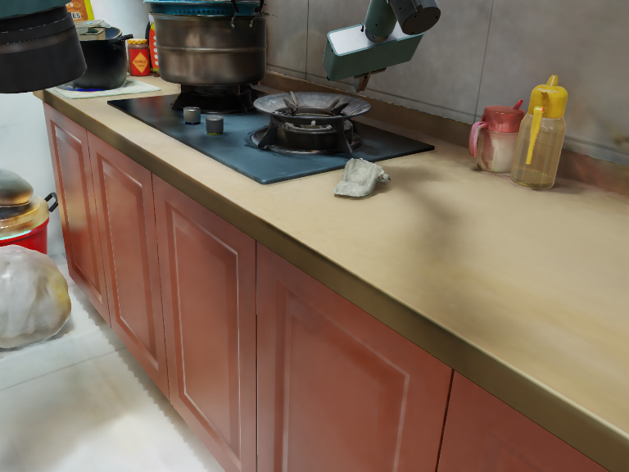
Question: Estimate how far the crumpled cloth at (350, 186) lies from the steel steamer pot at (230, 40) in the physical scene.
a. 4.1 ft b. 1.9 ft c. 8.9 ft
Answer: b. 1.9 ft

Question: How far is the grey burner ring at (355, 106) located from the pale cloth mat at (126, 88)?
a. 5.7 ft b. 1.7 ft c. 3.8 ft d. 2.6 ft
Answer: d. 2.6 ft

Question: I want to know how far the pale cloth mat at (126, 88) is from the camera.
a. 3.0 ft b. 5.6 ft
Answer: b. 5.6 ft

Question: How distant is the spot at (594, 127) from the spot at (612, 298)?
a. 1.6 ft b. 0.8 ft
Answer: a. 1.6 ft

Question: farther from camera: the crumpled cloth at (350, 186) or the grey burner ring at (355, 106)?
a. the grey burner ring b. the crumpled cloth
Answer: a. the grey burner ring

